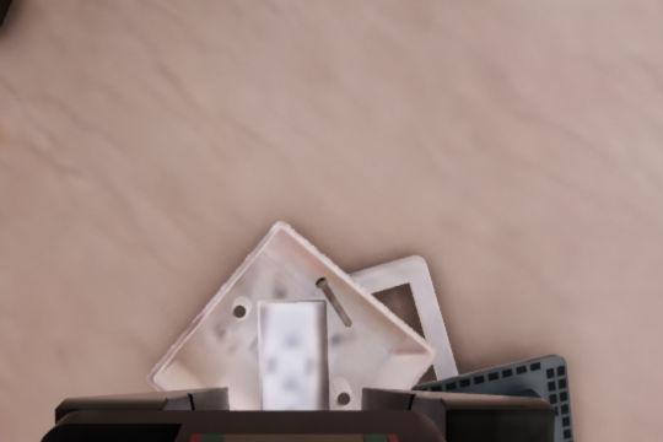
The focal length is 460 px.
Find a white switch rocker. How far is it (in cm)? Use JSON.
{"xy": [291, 388], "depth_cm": 21.5}
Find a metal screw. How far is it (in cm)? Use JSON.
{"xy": [338, 307], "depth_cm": 21.3}
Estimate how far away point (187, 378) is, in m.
0.208
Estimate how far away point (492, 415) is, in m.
0.085
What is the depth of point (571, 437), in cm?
21.6
